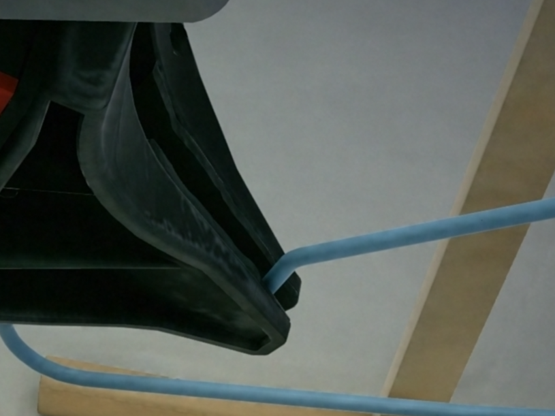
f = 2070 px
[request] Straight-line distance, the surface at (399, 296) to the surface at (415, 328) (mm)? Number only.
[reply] 147
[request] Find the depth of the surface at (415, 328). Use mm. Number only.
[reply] 702
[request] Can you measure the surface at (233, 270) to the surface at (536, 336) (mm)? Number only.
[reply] 456
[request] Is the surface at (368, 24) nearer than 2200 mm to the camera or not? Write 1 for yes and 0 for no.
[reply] 1
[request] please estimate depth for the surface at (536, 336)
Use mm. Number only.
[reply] 848
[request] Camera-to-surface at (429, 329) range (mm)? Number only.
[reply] 702
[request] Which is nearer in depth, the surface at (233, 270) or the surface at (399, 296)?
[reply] surface at (233, 270)
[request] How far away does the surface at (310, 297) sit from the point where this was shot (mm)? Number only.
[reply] 843
